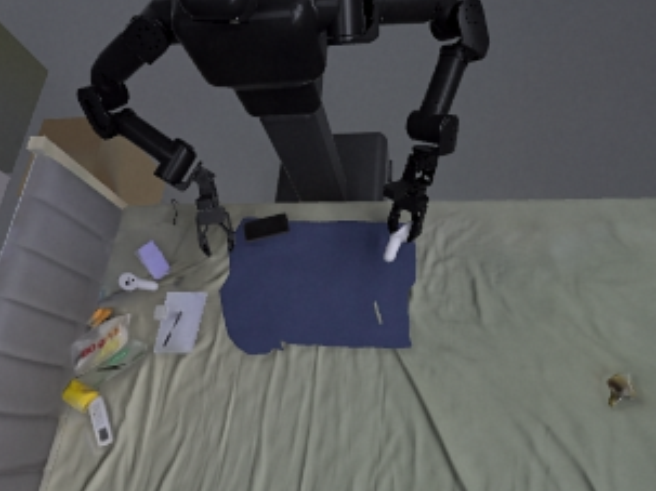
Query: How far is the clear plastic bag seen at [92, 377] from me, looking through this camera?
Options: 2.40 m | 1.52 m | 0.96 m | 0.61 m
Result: 1.52 m
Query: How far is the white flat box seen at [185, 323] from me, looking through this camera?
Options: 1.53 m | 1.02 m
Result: 1.53 m
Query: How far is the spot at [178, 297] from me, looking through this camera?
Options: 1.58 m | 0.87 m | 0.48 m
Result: 1.58 m
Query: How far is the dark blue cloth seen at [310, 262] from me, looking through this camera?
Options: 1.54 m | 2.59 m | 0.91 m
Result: 1.54 m
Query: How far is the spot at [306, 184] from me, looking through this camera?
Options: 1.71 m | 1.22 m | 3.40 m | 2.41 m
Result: 1.71 m
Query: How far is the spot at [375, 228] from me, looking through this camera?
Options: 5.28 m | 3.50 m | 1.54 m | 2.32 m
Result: 1.54 m
